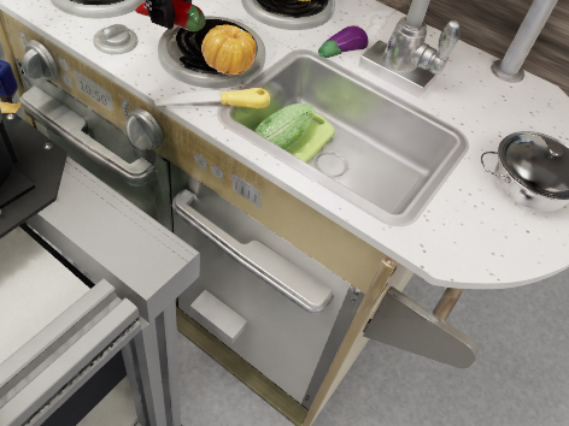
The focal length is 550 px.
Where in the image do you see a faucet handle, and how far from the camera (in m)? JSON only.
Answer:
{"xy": [428, 60], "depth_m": 0.659}

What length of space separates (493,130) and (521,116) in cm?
5.4

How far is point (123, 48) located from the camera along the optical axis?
26.16 inches

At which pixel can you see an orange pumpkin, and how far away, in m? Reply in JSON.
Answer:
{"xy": [213, 51], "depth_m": 0.605}

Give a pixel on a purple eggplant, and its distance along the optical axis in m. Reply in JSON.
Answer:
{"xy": [334, 46], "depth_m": 0.709}

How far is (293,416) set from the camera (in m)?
0.959

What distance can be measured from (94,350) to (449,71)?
55.9 centimetres

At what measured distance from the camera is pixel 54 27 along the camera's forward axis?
68.2 cm

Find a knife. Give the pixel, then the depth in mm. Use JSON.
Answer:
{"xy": [263, 99], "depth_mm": 624}

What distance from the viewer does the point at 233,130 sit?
0.610m

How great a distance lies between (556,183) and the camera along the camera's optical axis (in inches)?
22.23

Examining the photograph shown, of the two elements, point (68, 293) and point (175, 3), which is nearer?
point (68, 293)

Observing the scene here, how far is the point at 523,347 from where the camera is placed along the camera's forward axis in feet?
3.648

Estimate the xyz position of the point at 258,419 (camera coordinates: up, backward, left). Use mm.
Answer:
(-354, -961, 46)

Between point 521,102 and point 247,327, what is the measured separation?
517mm

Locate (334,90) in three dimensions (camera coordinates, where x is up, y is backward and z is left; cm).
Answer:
(16.1, -71.2, -6.4)

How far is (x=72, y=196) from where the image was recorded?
495mm

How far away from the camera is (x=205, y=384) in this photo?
0.985 meters

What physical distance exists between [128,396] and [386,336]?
1.192ft

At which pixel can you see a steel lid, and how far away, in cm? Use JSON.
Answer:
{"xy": [524, 157], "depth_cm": 58.0}

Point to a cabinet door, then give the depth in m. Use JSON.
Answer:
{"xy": [283, 284], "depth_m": 0.654}

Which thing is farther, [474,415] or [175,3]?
[474,415]

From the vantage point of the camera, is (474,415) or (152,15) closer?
(152,15)
